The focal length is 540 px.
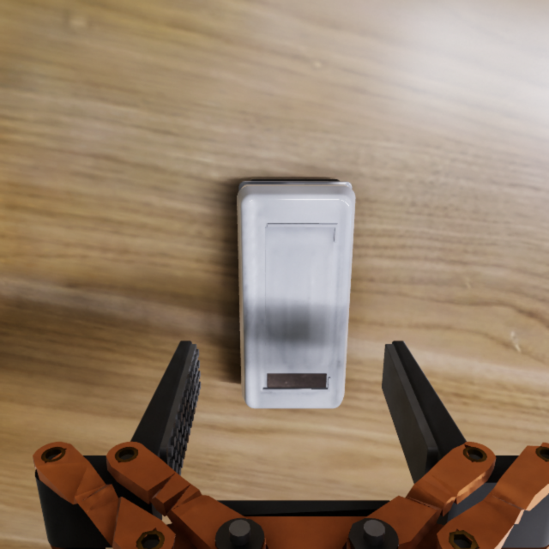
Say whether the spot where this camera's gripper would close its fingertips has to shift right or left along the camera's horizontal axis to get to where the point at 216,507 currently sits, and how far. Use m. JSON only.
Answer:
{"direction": "left", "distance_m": 0.020}

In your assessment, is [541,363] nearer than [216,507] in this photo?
No

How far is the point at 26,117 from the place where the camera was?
24.5 centimetres

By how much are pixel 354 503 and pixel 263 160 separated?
165 millimetres

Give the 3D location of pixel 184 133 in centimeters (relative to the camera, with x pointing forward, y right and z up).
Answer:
(24.8, -4.2, 6.5)

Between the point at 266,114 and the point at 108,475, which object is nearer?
the point at 108,475

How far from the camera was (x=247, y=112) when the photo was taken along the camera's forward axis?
9.64 inches

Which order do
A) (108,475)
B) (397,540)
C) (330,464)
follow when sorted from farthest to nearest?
(330,464)
(108,475)
(397,540)

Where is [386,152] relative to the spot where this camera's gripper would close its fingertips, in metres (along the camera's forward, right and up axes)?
(0.027, 0.045, 0.089)

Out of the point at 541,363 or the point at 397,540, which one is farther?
the point at 541,363

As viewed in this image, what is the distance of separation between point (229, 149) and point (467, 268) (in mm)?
132

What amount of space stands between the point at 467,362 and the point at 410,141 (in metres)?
0.124

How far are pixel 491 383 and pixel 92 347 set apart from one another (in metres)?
0.217

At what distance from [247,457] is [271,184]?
0.163 meters

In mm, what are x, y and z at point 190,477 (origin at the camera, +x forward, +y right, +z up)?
(319, -50, -120)

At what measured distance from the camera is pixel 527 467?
136 millimetres

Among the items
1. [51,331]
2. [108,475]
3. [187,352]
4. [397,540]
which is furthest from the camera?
[51,331]

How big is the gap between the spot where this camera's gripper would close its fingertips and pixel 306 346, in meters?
0.032

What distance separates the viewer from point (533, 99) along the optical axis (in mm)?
243

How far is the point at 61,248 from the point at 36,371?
0.074 metres

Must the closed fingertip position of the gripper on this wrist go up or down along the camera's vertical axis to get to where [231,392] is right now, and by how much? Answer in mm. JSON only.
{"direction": "down", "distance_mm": 33}

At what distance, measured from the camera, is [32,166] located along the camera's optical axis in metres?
0.254

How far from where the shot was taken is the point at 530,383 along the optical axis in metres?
0.296

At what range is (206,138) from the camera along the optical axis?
24.9cm

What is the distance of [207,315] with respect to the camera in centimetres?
28.1

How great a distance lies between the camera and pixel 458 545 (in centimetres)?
11.6

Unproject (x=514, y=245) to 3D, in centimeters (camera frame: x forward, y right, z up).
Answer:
(26.8, 11.9, 1.4)
